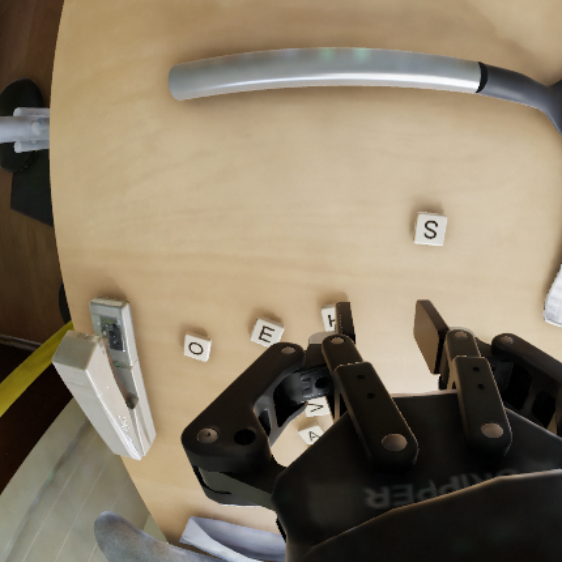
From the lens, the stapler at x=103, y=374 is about 20 centimeters away.
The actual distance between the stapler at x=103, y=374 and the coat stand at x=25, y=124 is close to 44 centimeters.
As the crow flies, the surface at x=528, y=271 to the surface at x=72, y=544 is 97 centimeters.
